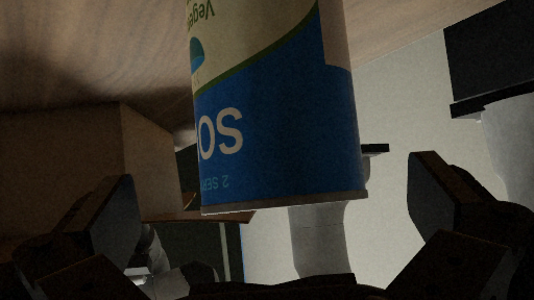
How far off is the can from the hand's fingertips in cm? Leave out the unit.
3.4
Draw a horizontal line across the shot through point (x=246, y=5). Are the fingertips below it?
yes
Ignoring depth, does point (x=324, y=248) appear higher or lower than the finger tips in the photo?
lower
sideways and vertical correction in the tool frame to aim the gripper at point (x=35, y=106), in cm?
left 19.3 and down 4.2
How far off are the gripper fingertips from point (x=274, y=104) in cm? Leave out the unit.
2.7
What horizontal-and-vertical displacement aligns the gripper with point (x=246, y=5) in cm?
left 0.8 and up 5.3
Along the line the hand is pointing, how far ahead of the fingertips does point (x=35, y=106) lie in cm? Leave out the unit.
24.4
